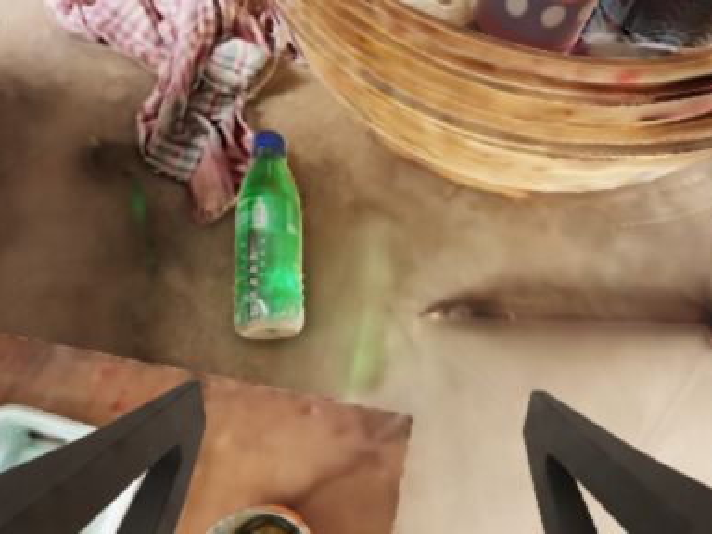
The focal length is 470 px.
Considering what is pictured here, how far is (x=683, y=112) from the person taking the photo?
317 mm

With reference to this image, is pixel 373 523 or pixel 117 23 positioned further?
pixel 117 23

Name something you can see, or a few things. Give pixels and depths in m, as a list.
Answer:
- green plastic bottle (271, 236): 0.365 m

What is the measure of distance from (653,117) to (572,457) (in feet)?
1.03

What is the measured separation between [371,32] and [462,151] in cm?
11.4

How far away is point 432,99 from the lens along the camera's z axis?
12.67 inches

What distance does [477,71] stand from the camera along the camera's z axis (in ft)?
0.91

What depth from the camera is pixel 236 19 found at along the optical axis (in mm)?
467

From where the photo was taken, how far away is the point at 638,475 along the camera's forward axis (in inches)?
2.73

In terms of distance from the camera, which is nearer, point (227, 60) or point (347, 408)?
point (347, 408)

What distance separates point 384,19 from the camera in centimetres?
28.3

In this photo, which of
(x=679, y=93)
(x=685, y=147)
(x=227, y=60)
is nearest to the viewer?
(x=679, y=93)

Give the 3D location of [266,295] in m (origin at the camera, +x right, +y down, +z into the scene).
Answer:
(-0.066, 0.021, 0.349)

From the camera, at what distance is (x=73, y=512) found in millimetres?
69

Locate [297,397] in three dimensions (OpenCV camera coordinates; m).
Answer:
(-0.037, 0.084, 0.304)

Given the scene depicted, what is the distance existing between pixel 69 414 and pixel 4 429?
0.101ft

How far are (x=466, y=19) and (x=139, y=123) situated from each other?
1.008 feet

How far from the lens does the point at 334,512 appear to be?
282 mm
